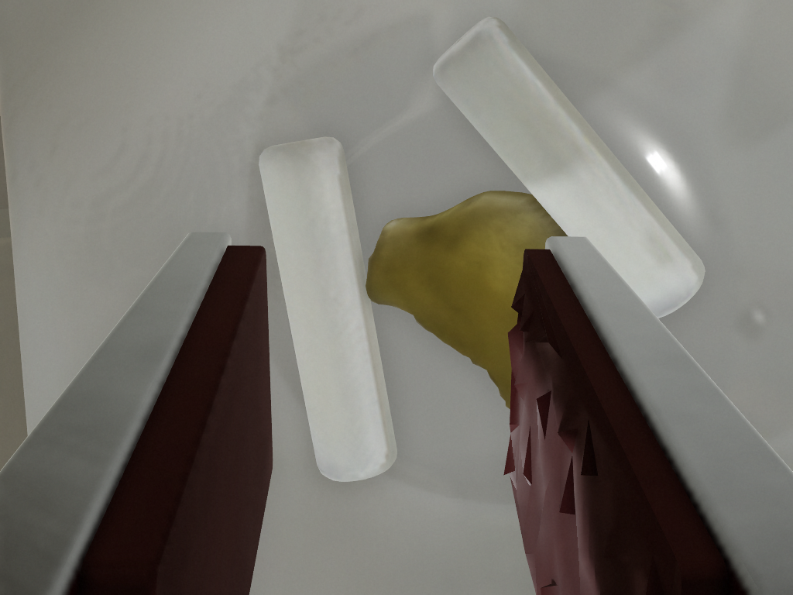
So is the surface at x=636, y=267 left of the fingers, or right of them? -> right
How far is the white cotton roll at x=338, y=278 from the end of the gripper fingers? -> approximately 2.5 cm
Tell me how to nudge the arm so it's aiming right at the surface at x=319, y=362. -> left 0.7 cm, then down 1.1 cm
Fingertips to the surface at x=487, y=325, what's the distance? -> approximately 2.8 cm
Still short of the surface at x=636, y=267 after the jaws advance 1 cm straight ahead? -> yes
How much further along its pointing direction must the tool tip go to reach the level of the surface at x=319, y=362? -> approximately 2.2 cm
